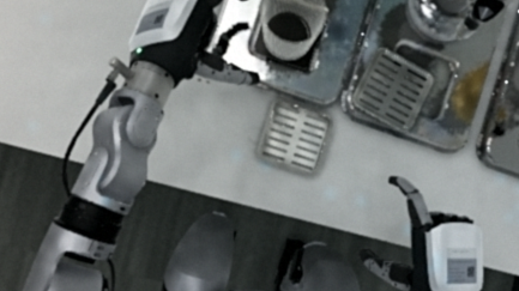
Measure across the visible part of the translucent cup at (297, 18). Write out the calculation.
Actual size ≈ 9.4 cm
Edge pixels: (261, 18), (326, 18)
Apparent size = 326 − 261 = 65 px
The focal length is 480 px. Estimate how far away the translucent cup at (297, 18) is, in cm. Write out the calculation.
Depth = focal length × actual size ÷ apparent size = 480 × 9.4 ÷ 65 = 69.4 cm
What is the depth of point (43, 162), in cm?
135.2
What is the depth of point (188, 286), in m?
0.71
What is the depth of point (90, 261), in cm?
49.7
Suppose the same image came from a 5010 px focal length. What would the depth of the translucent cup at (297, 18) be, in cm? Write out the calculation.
Depth = focal length × actual size ÷ apparent size = 5010 × 9.4 ÷ 65 = 724.5 cm
